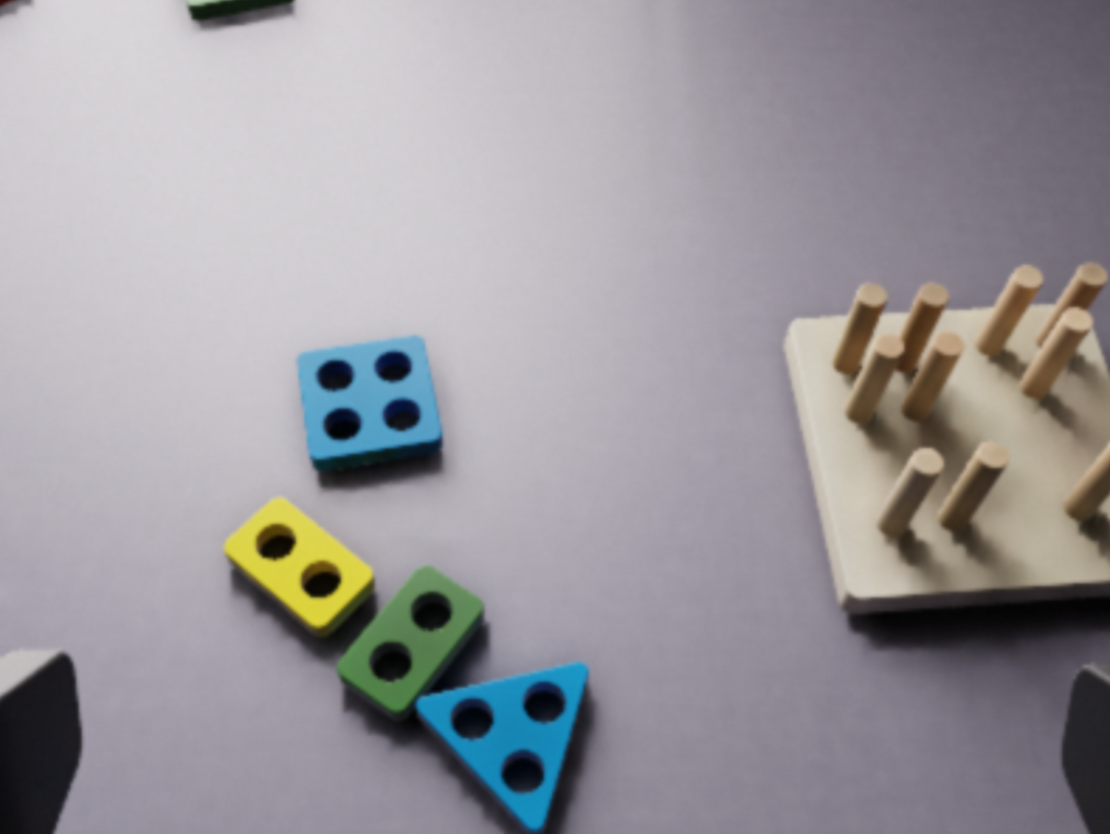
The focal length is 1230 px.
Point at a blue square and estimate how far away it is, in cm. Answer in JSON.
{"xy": [336, 407], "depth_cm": 41.4}
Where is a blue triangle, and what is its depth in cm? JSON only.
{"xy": [522, 736], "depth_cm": 36.1}
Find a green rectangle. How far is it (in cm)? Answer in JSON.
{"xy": [466, 610], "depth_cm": 38.0}
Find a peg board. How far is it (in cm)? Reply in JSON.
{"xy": [981, 460], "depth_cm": 36.3}
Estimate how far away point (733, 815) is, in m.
0.360
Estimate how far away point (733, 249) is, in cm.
46.3
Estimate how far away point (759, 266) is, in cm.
46.0
